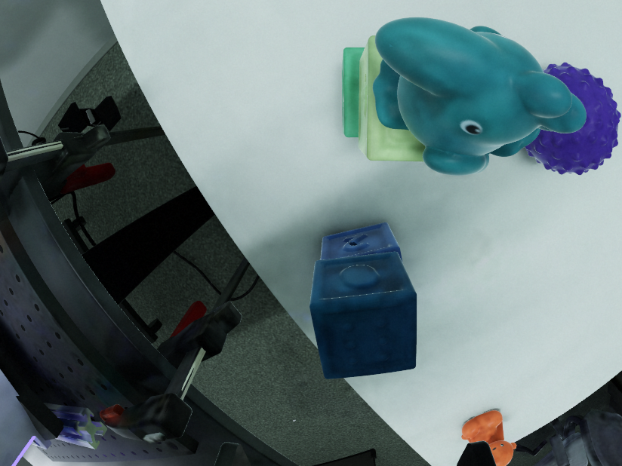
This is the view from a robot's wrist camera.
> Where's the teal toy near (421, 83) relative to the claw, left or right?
right
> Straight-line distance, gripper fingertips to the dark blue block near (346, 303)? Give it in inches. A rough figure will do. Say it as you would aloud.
three inches
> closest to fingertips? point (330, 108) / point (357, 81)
point (357, 81)
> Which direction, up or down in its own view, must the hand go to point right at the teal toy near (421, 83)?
up
